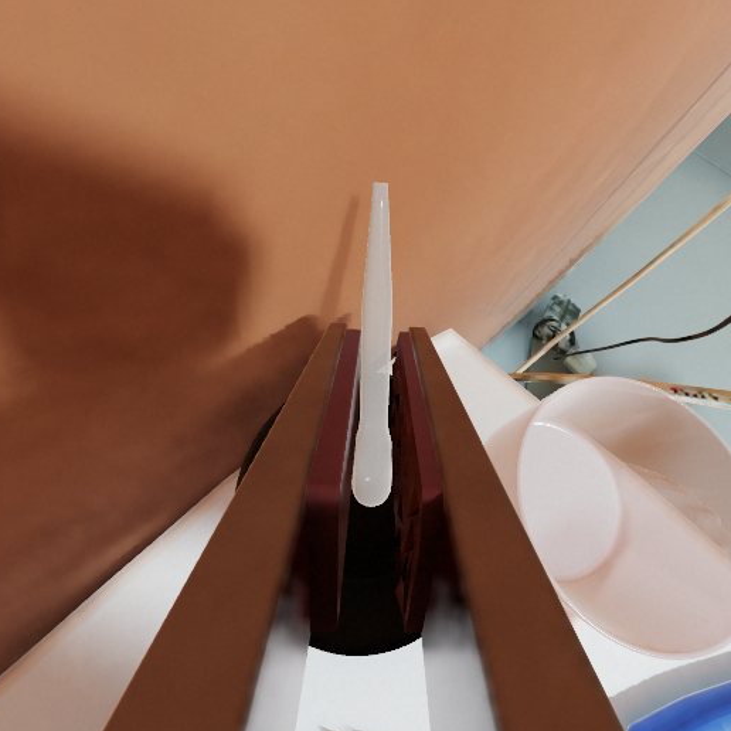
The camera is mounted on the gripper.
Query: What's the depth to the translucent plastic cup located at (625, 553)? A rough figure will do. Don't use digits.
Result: Thirteen centimetres.
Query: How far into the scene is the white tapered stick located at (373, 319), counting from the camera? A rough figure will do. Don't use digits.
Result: Seven centimetres.
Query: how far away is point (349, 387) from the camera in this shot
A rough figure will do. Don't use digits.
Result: Five centimetres.
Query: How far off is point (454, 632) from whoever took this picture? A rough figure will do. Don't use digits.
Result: Three centimetres.
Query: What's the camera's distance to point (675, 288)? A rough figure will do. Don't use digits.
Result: Ninety-eight centimetres.
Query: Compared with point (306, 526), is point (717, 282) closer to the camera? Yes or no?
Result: No.
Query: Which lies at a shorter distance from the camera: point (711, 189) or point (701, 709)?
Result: Point (701, 709).
